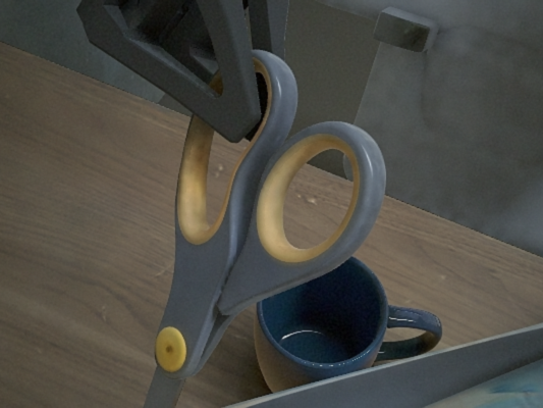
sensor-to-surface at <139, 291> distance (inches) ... 23.4
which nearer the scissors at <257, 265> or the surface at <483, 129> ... scissors at <257, 265>
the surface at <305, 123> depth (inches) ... 71.2
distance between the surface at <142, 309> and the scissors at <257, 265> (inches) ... 14.1
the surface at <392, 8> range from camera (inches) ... 32.9
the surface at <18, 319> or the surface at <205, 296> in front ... surface at <205, 296>
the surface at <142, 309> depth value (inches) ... 23.1
